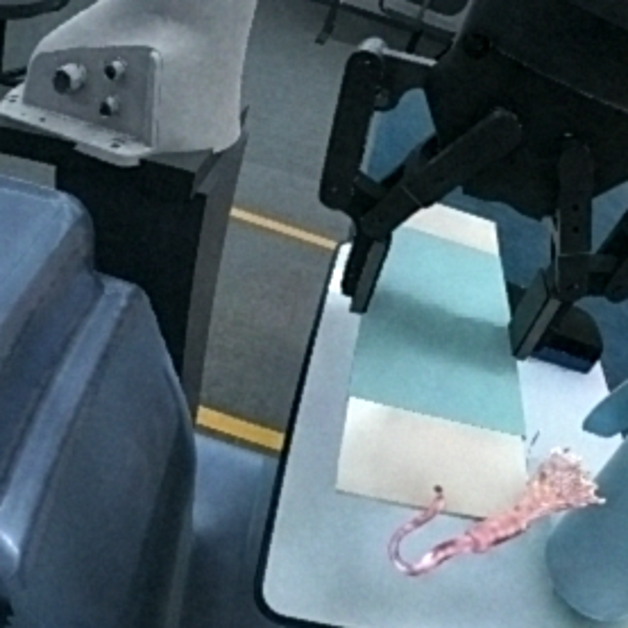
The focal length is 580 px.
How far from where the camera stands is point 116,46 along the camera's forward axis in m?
0.395

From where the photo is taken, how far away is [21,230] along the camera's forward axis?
0.319 metres

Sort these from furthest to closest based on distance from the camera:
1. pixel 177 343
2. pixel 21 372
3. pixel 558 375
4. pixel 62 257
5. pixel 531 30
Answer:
1. pixel 177 343
2. pixel 558 375
3. pixel 62 257
4. pixel 21 372
5. pixel 531 30

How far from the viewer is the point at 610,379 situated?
0.401 m

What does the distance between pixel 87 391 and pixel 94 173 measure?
0.185 metres

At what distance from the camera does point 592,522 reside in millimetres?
222

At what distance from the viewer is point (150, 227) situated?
1.581ft

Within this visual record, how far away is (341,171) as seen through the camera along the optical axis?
198 millimetres

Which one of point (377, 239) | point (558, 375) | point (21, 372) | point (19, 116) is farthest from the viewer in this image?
point (19, 116)

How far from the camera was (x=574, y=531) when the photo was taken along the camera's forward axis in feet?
0.771

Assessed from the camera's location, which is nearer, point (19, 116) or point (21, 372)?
point (21, 372)

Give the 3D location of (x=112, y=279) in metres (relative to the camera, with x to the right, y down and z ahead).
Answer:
(-0.154, -0.027, 0.423)

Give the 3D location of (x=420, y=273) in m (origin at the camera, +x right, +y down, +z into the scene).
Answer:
(0.049, -0.019, 0.267)

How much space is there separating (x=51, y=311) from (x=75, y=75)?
0.649 feet

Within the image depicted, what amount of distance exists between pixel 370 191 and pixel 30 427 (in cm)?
23.5

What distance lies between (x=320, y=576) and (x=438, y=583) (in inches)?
2.18

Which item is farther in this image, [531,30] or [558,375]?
[558,375]

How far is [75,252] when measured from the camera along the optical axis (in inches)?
13.64

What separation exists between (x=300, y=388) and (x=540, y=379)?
0.172 meters

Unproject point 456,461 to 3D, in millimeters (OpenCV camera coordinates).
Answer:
(47, 50, 186)

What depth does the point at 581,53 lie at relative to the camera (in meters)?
0.135

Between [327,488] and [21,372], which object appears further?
[21,372]

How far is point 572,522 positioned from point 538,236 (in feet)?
1.254
